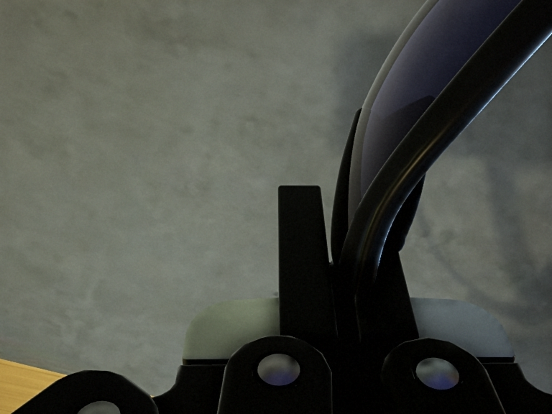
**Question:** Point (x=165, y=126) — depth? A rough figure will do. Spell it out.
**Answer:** sixteen centimetres

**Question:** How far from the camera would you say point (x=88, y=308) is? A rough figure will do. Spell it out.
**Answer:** nineteen centimetres

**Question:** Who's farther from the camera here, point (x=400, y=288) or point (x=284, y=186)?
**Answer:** point (x=284, y=186)

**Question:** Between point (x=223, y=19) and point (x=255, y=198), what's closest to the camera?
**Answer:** point (x=223, y=19)

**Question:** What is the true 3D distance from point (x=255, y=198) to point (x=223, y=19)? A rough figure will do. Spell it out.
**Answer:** five centimetres

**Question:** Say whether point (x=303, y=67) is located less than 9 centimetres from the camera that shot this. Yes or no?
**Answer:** no

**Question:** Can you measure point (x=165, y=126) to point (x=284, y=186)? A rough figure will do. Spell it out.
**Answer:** six centimetres

